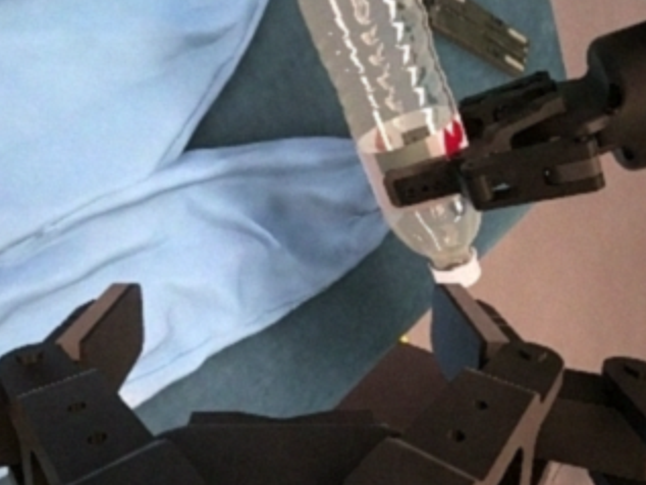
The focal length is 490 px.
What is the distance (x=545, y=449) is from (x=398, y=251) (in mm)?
477

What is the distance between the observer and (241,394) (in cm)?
46.8

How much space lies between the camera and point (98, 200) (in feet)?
1.10

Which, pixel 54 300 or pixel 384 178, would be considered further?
pixel 54 300

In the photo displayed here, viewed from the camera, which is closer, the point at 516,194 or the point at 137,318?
the point at 137,318

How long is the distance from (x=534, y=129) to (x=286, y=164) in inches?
8.88

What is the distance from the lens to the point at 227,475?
2.85 inches

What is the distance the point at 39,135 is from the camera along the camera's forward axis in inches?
12.79

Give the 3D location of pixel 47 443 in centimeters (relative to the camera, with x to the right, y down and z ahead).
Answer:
(-3.7, 2.7, 6.9)

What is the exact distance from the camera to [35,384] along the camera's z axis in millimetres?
90

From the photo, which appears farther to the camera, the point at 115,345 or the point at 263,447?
the point at 115,345

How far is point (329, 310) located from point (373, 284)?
0.220 feet

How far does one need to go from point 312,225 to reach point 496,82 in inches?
14.52

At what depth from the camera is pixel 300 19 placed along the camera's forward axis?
45.6 centimetres

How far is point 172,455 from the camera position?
2.51 inches

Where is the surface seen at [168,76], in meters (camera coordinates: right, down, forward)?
(-0.121, -0.131, 0.367)

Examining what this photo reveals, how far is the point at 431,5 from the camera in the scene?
542 millimetres
